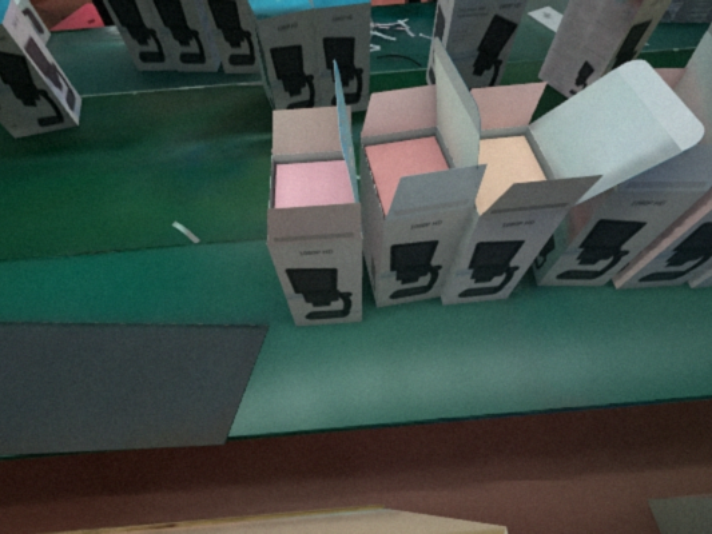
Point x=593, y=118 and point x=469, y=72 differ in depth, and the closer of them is point x=593, y=118.
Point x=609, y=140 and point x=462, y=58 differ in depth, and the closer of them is point x=609, y=140.
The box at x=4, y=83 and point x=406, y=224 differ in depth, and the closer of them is point x=406, y=224.
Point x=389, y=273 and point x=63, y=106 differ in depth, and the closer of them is point x=389, y=273.
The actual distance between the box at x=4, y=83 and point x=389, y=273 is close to 0.92 meters.
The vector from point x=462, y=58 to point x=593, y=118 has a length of 0.47 meters.
